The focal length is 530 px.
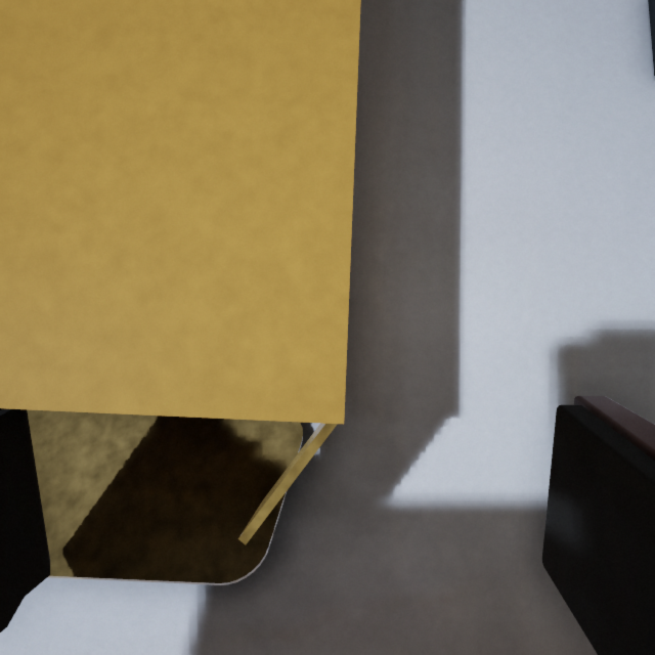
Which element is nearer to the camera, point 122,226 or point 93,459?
point 122,226

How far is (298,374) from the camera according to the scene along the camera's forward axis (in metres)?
0.066

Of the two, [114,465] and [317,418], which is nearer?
[317,418]

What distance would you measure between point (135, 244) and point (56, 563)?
0.056m

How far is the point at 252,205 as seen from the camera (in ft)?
0.227

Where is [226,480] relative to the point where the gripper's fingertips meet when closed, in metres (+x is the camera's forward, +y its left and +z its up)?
(0.018, 0.014, -0.005)

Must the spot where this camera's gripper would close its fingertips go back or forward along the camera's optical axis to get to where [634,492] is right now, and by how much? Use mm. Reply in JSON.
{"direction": "back", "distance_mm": 21}

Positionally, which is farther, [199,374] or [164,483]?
[164,483]

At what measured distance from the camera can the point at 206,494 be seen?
0.093 metres

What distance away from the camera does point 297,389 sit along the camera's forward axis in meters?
0.066

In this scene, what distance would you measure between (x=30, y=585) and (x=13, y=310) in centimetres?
3.8

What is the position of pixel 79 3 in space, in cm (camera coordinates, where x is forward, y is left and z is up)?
(7.3, 3.4, 4.5)

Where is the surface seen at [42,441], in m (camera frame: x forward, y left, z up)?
(0.098, 0.053, -0.021)

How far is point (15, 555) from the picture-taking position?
2.74 inches

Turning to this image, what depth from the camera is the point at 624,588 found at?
57 millimetres

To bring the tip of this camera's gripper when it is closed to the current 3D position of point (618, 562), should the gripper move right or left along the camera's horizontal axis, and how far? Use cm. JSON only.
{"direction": "right", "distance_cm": 3.6}

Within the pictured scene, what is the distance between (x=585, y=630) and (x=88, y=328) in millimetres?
72

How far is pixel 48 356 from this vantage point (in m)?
0.066

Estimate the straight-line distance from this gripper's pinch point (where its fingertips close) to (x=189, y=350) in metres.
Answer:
0.026

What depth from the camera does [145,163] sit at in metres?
0.070

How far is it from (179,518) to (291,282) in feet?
0.162

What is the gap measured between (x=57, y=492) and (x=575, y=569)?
8.3 cm

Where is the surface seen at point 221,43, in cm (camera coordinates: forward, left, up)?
(7.2, 1.4, 3.9)

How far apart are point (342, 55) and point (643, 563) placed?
0.231 feet

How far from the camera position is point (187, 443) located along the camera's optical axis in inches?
3.89
